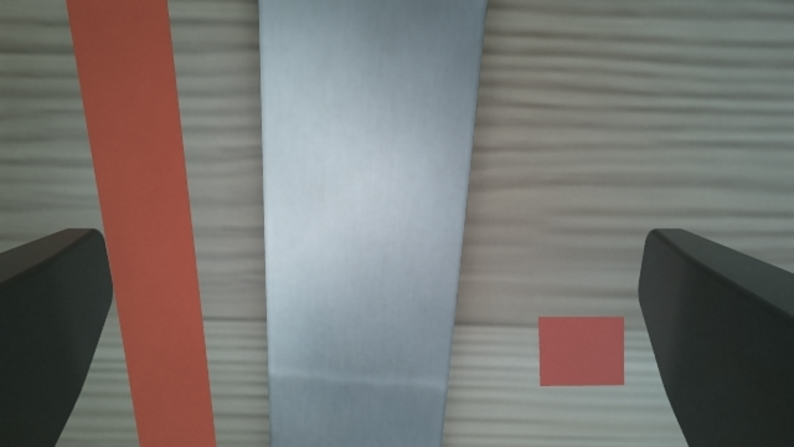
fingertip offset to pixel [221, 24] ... 3.2 cm to the left, 2.0 cm up, 6.5 cm forward
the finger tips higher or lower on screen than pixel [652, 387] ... higher
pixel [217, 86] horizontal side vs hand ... left
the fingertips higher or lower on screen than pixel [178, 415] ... higher
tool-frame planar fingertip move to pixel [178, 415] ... 5.3 cm to the left, 7.8 cm down
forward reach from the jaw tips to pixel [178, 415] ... 6.5 cm
